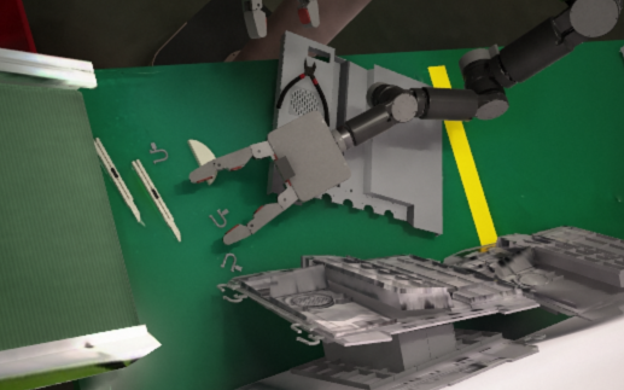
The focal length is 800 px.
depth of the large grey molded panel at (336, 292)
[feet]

4.6

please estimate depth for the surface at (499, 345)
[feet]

4.5

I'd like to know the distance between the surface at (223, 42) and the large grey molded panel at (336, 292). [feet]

3.8

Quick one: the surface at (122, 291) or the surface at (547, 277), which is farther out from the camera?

surface at (547, 277)

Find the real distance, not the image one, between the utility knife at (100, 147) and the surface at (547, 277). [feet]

3.0

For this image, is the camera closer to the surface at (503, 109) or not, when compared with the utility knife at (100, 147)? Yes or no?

no

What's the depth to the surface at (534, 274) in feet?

5.3

